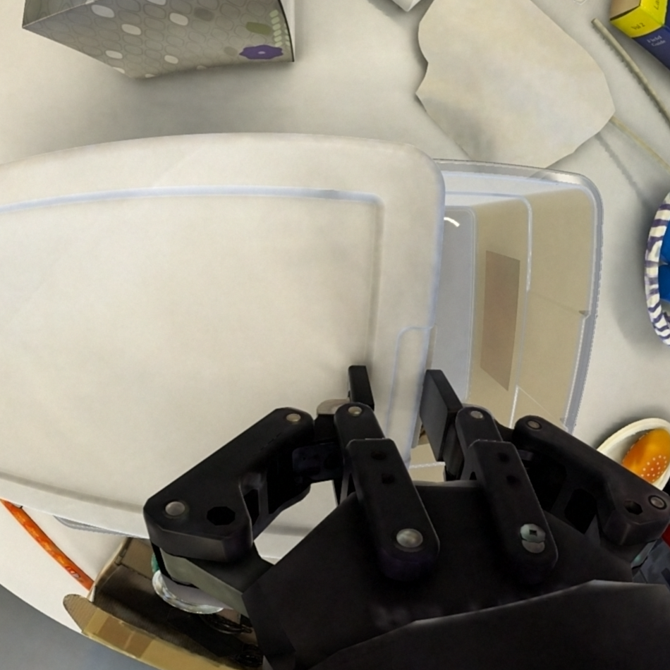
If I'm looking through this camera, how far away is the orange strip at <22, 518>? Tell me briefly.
14.2 in from the camera.
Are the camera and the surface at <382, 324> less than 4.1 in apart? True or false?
False.
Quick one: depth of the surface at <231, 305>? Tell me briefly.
Depth: 6.3 in.
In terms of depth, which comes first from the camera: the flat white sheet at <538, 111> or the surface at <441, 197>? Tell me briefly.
The surface at <441, 197>, I think.
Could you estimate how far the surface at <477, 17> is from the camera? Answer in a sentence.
The depth is 8.1 in.
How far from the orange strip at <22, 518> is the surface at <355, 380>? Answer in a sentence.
The distance is about 18.9 in.
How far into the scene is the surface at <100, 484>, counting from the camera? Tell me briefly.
7.4 in, roughly.
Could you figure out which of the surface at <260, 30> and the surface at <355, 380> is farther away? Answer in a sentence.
That would be the surface at <260, 30>.
